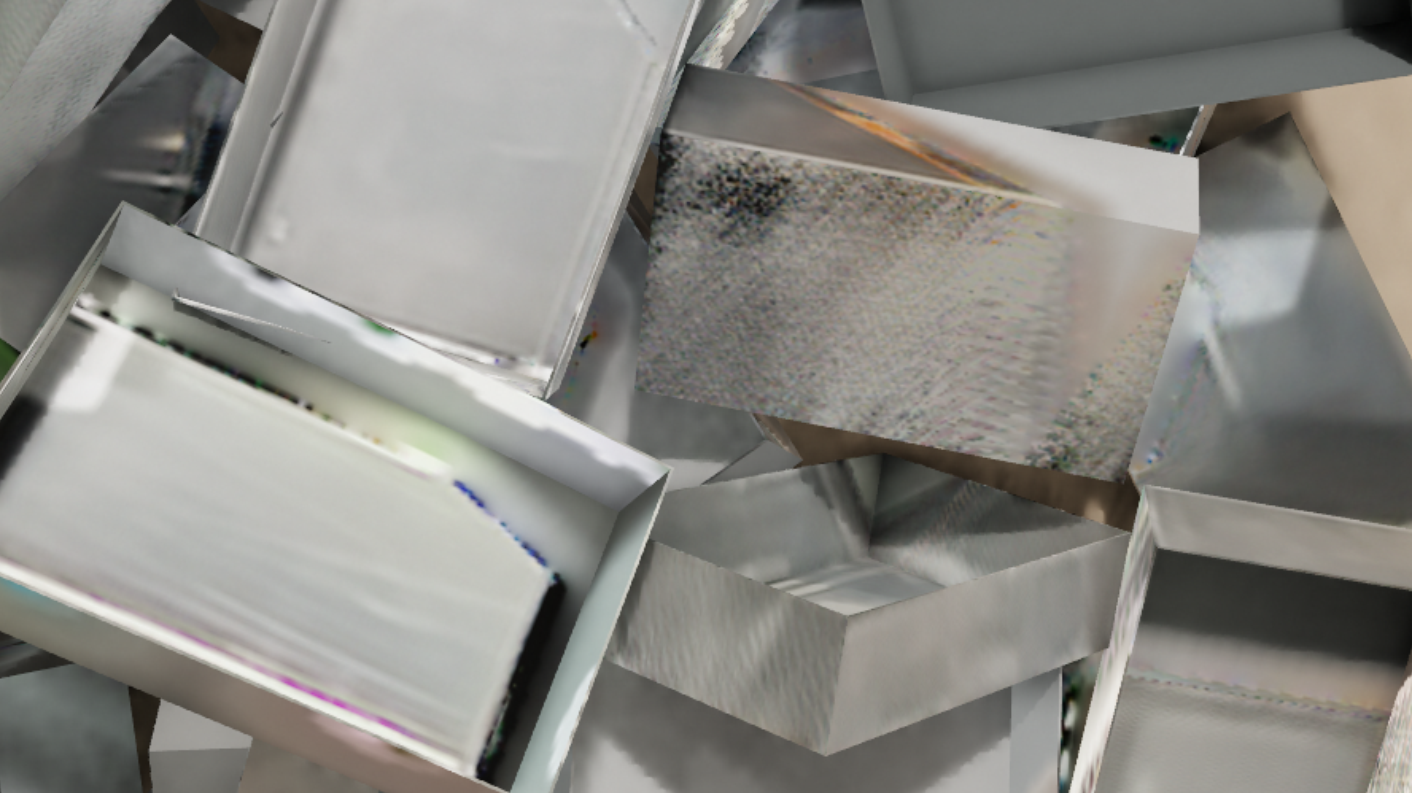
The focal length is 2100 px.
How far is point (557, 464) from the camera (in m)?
0.746
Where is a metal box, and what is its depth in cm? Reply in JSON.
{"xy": [1021, 266], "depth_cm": 78.6}
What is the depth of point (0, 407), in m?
0.658
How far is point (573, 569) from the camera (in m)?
0.745
